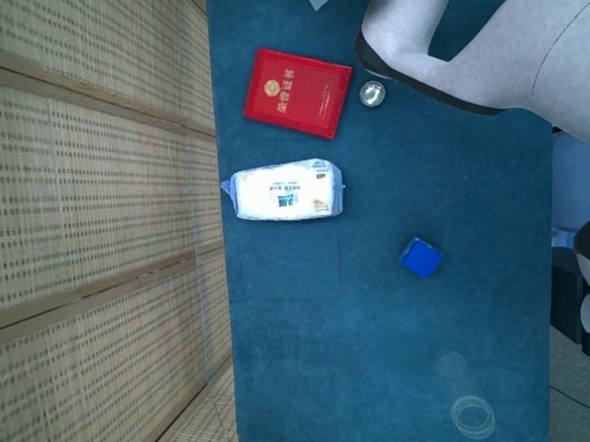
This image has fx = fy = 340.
Input: Work out how far the small blue block near x=413, y=256 is from the camera's viewpoint. Roughly is fine. Don't use digits.
Output: sixty-eight centimetres
Input: Work out how far the white tissue pack near x=316, y=177 is from the camera's viewpoint. Roughly is fine. Don't use digits.
Output: sixty-seven centimetres
Input: Work out how far the clear cylindrical container near x=462, y=404 is from the camera's viewpoint. Roughly is fine. Don't use digits.
Output: fifty-five centimetres
Input: Work out how far the point at x=401, y=223 is from the camera's viewpoint. Roughly is fine. Don't use digits.
Output: seventy-three centimetres
Input: Work out how far the point at x=502, y=412 is from the camera's viewpoint. Roughly is fine. Don't use digits.
Output: seventy-one centimetres
Input: Work out how far the red certificate booklet near x=304, y=101 is from the camera's viewpoint. Roughly is fine. Don't use digits.
Output: seventy-four centimetres
